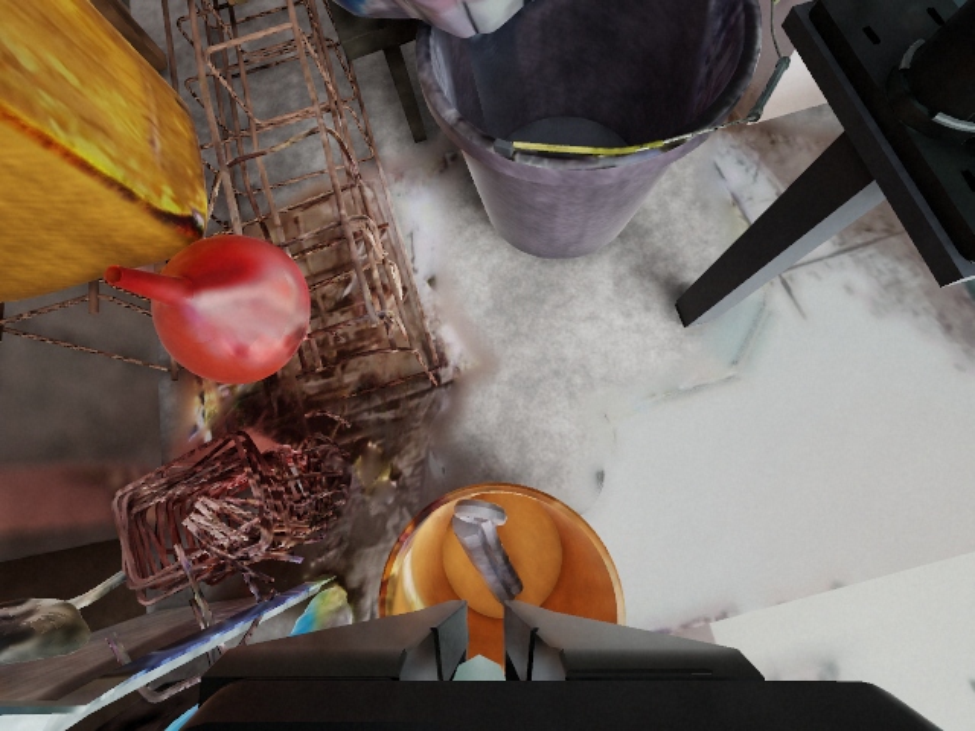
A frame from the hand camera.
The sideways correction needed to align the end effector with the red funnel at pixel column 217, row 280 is 233 millimeters left.
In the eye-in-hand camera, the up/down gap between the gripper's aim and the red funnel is 172 millimeters up.
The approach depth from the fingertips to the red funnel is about 201 millimeters.
